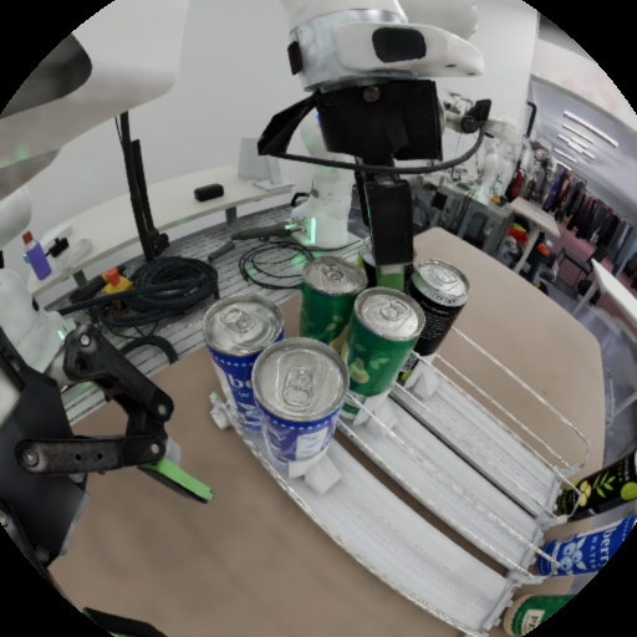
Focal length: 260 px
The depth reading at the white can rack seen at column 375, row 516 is 18.1 centimeters.
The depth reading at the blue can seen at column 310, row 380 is 13.3 centimeters.
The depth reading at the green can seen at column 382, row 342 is 16.3 centimeters.
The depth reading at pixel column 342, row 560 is 15.7 centimeters.
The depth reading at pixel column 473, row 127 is 13.3 centimeters.
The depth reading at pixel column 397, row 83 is 11.3 centimeters.
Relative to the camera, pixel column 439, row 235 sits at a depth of 62.7 centimeters.
